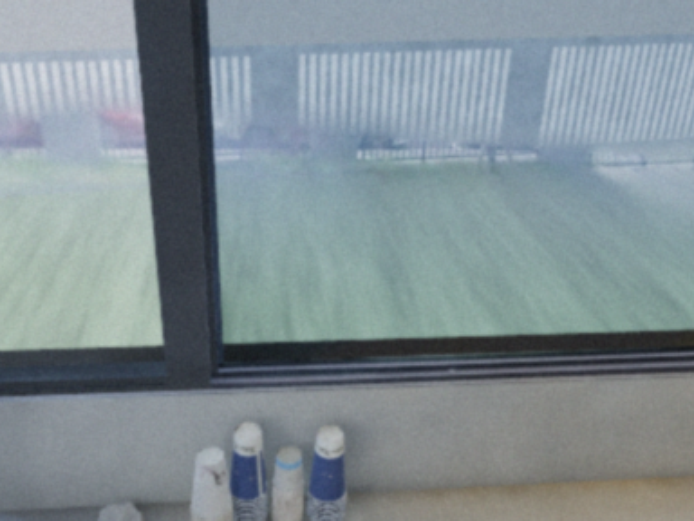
- Which lies at the greater depth: the surface at (188, 58) or the surface at (295, 435)? Reply in plain English.
- the surface at (295, 435)
- Estimate the distance that separates the surface at (541, 409) and the surface at (246, 407). Answer in centimeters. Roughly is fine. Reply in plain English.
- About 67 centimetres, straight-line.
- Give me the direct distance from the surface at (313, 413) to the surface at (295, 435). Answer in centimeters. Roughly is fine. Reply in plain English.
- approx 7 centimetres
- Figure out whether the surface at (246, 407) or the surface at (161, 69) is nearer the camera. Reply in plain English.
- That would be the surface at (161, 69).
